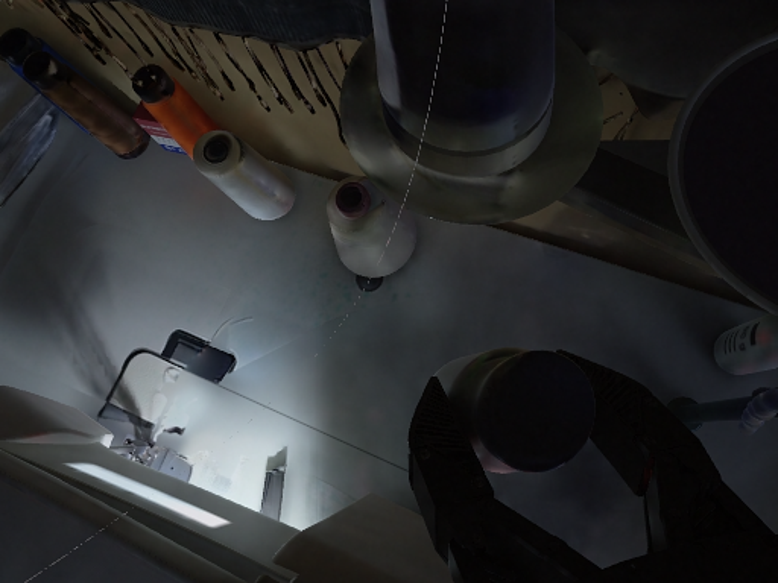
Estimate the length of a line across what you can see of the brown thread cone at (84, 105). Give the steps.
Actual size ≈ 3.9 cm
Edge pixels: (72, 119), (98, 89)
Size in the image = √((98 − 72)² + (119 − 89)²) = 40 px
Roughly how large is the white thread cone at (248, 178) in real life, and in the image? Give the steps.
Actual size ≈ 10.7 cm
Edge pixels: (199, 138), (287, 210)
Size in the image = √((287 − 199)² + (210 − 138)²) = 114 px
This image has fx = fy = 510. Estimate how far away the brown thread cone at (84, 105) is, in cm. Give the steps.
Distance = focal length × actual size ÷ size in the image = 510 × 3.9 ÷ 40 = 49.7 cm
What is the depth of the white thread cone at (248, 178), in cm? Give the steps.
Distance = focal length × actual size ÷ size in the image = 510 × 10.7 ÷ 114 = 47.9 cm
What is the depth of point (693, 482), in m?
0.20
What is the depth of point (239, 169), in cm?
44.0
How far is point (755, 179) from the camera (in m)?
0.17
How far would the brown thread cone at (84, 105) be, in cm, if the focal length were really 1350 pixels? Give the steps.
Distance = focal length × actual size ÷ size in the image = 1350 × 3.9 ÷ 40 = 131.6 cm
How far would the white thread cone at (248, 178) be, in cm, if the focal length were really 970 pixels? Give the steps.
Distance = focal length × actual size ÷ size in the image = 970 × 10.7 ÷ 114 = 91.0 cm
